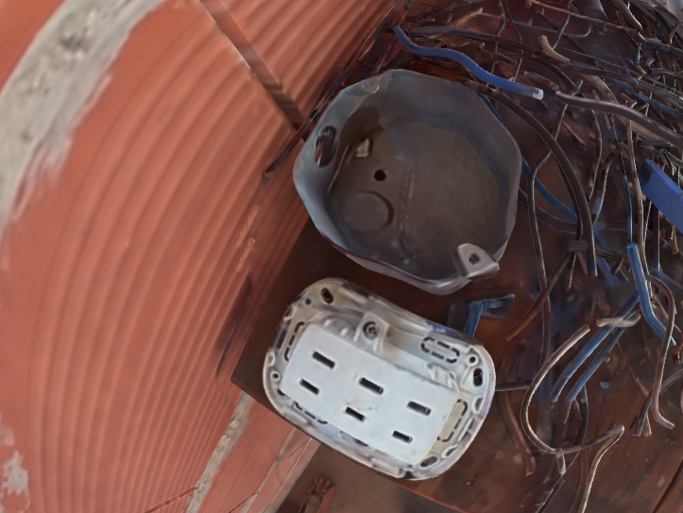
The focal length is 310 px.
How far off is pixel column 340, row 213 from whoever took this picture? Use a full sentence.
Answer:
The distance from the camera to pixel column 340, row 213 comes out to 0.150m.
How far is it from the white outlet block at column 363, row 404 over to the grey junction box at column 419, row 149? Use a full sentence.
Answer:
A straight line from the white outlet block at column 363, row 404 to the grey junction box at column 419, row 149 would be 0.123m long.
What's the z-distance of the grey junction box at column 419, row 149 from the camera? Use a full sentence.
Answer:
From where the picture was taken, the grey junction box at column 419, row 149 is about 0.149m away.
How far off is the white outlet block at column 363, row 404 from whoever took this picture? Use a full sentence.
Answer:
Relative to the camera, the white outlet block at column 363, row 404 sits at a depth of 0.100m.
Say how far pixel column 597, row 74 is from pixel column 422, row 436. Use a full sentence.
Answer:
The distance of pixel column 597, row 74 from pixel column 422, row 436 is about 0.192m.
